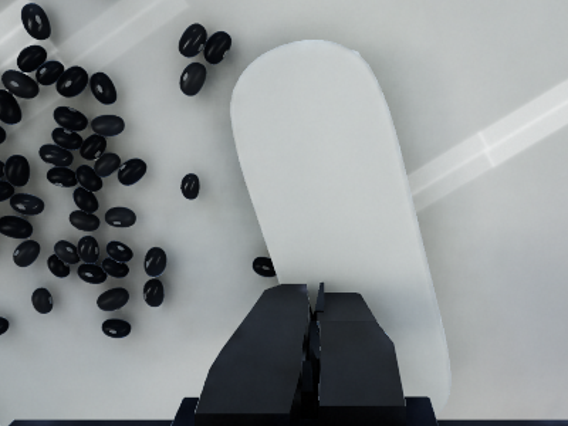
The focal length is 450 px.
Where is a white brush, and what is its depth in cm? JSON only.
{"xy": [347, 159], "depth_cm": 10.0}
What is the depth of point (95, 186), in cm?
12.6
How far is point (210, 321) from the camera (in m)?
0.141
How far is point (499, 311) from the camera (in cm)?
14.0
